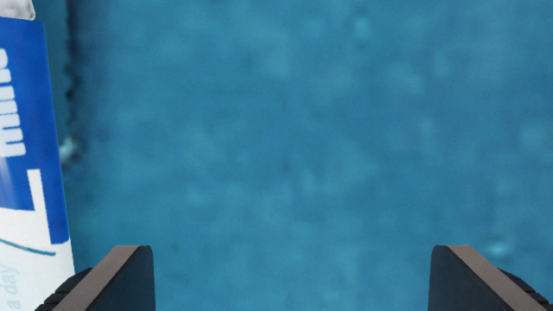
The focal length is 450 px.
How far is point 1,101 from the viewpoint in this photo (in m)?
0.14

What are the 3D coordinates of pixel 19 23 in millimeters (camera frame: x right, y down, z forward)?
(-79, -40, 138)

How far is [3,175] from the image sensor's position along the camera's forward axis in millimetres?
146

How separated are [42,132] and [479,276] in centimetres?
13.6

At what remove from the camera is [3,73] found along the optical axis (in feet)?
0.45

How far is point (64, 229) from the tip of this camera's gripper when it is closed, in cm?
10.1

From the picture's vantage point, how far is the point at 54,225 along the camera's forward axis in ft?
0.52

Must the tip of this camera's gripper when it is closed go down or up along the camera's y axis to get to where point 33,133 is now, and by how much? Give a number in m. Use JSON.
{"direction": "up", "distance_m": 0.037}

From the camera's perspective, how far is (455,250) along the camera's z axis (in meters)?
0.09

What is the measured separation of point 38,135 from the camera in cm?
14.9

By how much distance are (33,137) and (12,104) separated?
12 millimetres

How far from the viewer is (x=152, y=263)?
0.10 meters

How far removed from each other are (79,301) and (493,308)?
2.59 inches

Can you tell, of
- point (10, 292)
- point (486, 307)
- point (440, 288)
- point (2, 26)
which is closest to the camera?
point (486, 307)

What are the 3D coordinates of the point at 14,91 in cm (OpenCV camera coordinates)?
(-8.1, -2.0, 14.1)

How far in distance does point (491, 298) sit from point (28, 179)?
0.460 feet

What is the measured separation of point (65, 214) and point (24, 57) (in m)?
0.06

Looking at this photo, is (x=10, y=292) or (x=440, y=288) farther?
(x=10, y=292)

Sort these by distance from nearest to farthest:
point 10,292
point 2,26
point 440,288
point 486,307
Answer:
point 486,307 < point 440,288 < point 2,26 < point 10,292

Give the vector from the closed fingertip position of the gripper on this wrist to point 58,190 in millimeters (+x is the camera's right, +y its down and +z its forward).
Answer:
(-80, -17, 59)

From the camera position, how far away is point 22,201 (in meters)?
0.15

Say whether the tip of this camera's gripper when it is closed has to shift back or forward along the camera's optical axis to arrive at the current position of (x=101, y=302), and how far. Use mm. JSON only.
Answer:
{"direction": "back", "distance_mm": 28}

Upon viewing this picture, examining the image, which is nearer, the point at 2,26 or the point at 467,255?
the point at 467,255

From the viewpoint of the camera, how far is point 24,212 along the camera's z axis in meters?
0.15

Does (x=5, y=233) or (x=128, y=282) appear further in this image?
(x=5, y=233)

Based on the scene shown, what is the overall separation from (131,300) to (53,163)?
88 mm

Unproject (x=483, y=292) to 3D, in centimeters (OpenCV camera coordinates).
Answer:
(3.5, 2.3, 7.6)
